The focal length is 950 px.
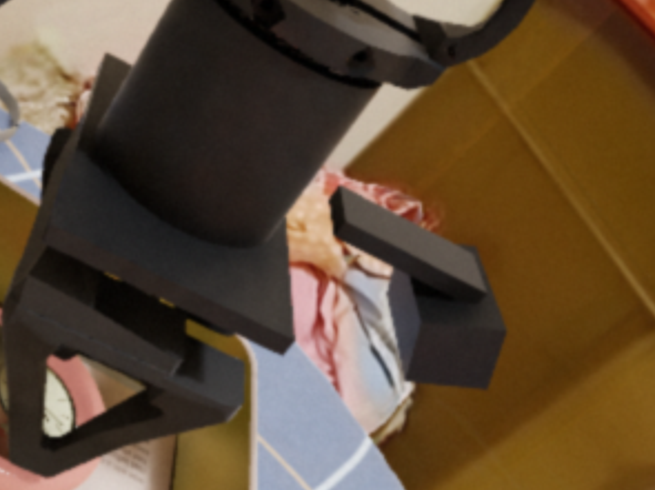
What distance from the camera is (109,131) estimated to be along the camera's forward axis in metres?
0.240

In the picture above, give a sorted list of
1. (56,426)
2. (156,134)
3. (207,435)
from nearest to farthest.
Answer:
(156,134), (56,426), (207,435)

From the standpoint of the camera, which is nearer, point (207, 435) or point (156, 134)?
point (156, 134)

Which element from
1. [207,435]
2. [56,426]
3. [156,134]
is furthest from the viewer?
[207,435]

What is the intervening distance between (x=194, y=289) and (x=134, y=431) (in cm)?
6.2

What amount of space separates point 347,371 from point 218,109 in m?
1.075

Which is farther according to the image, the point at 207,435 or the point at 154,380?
the point at 207,435

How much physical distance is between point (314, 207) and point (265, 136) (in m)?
1.094

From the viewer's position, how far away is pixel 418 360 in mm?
278

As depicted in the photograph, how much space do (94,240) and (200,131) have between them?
3.7 centimetres

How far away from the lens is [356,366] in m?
1.289

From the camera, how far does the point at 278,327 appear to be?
0.231 metres

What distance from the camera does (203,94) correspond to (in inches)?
8.71

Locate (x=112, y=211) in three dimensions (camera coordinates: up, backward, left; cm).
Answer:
(0.8, -22.6, 5.2)

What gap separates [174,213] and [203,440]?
148 mm

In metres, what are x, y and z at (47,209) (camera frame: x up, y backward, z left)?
(0.009, -0.250, 0.076)

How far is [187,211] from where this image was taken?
0.235 meters

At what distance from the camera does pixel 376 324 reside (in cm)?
135.6

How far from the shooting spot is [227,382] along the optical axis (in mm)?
251

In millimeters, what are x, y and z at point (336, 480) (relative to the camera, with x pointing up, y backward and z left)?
(-107, -439, -3)

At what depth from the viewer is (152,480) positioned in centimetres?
34.6

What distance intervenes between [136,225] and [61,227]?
23 mm
